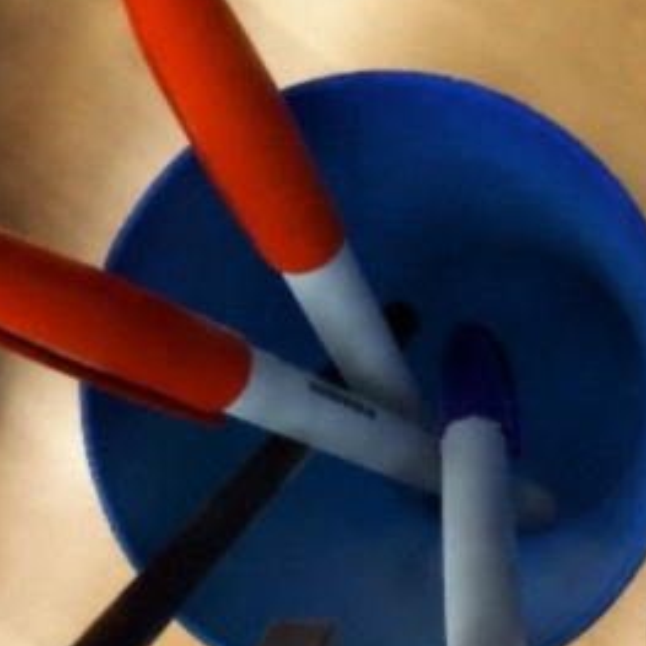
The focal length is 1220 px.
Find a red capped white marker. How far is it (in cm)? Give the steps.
Position in the image: (327, 300)
Endpoints: (334, 363), (392, 334)
Apparent size = sqrt((392 - 334)**2 + (363 - 334)**2) = 65 px
Physical size ~ 1.0 cm
Depth = focal length * physical size / apparent size = 1220 * 1.0 / 65 = 18.8 cm
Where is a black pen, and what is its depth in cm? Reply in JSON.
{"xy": [173, 580], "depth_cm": 15.5}
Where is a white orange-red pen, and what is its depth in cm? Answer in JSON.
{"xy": [278, 396], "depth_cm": 17.6}
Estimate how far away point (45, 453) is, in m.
0.271
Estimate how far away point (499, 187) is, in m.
0.199
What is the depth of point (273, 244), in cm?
16.3
